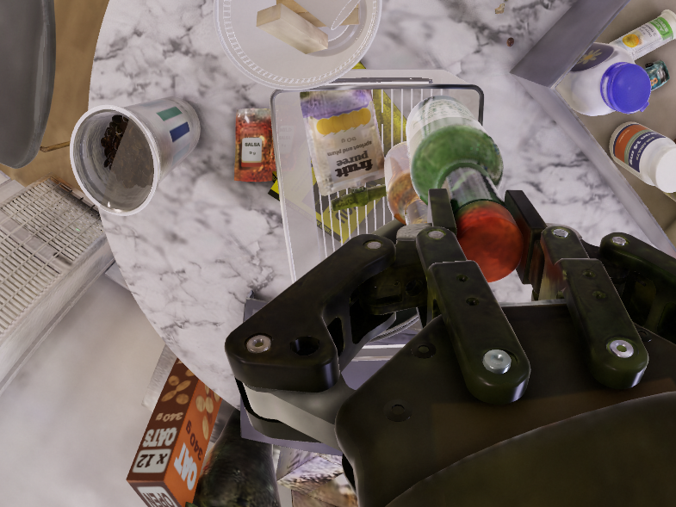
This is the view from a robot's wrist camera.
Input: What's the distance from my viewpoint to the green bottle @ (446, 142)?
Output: approximately 19.3 centimetres
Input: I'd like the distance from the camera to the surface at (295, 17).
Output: approximately 32.1 centimetres
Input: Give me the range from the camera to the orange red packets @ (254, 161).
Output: approximately 43.9 centimetres
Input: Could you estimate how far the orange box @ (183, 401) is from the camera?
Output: approximately 66.9 centimetres
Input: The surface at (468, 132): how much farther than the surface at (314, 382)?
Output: approximately 11.0 centimetres
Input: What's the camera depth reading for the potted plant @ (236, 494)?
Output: approximately 64.0 centimetres
